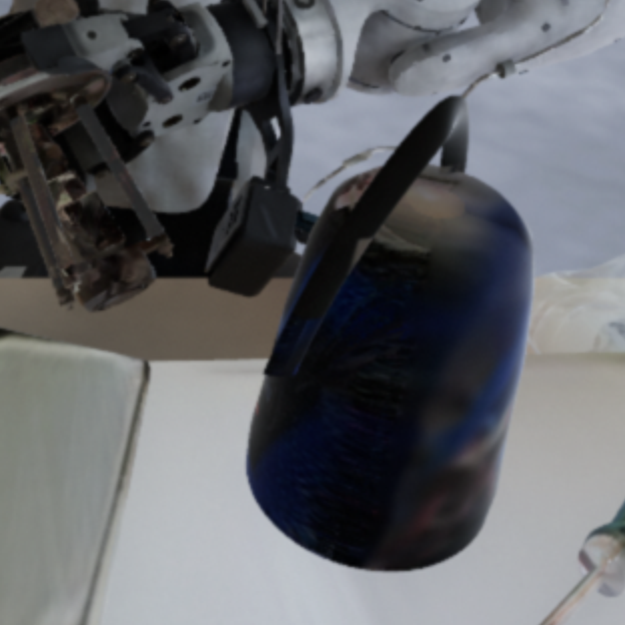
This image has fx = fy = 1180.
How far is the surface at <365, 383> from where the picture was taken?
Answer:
15.1 inches
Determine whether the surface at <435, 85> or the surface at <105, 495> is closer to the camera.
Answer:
the surface at <105, 495>
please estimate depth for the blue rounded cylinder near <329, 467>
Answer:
16.0 inches
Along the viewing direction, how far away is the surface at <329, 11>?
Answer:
24.7 inches
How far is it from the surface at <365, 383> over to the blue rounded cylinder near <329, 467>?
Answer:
1.5 inches
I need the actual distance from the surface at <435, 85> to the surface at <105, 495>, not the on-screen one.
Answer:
14.1 inches
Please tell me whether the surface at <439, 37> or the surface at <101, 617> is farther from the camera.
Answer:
the surface at <439, 37>
